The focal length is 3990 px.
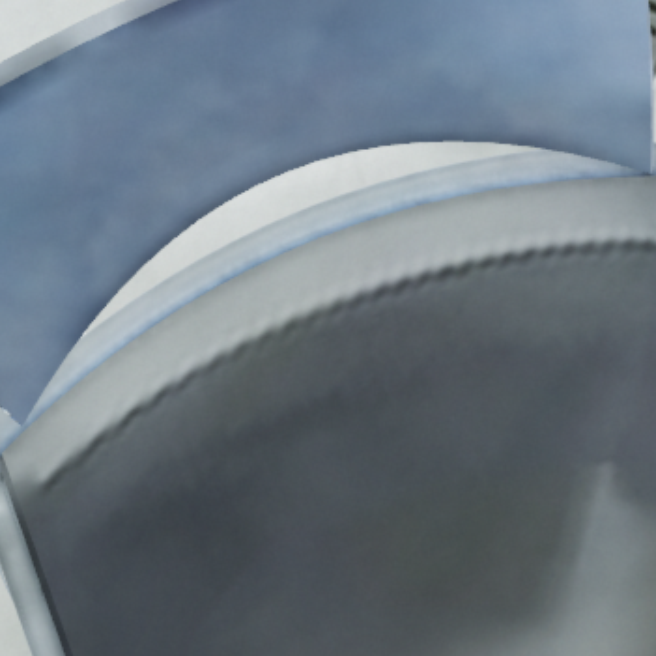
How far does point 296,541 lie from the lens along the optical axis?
2.248 m

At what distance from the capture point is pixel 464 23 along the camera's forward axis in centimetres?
207.8

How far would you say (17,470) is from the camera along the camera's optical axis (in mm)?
2296

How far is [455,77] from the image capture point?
2.133 meters

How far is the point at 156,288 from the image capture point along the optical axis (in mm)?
2317

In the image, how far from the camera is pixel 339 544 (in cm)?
224.2

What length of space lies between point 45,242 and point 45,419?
21.2 cm

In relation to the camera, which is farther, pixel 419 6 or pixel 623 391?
pixel 623 391

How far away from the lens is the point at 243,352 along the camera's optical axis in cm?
229.8

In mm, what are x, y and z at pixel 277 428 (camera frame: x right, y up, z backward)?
(-29, -58, -2276)

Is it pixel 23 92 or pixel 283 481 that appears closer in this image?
pixel 23 92

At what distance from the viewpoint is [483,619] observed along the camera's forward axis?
221.1 cm

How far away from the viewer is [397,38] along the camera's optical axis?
208.5 centimetres

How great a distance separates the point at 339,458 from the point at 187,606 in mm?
120

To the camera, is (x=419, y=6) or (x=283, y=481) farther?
(x=283, y=481)

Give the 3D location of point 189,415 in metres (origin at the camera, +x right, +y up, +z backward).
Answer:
(-0.079, -0.050, -2.289)

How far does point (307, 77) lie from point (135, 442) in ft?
0.943

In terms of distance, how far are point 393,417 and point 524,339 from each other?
87 millimetres

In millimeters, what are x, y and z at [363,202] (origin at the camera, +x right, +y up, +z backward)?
(21, 73, -2314)

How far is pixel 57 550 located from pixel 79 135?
310 millimetres

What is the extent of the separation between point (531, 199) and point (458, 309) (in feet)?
0.259
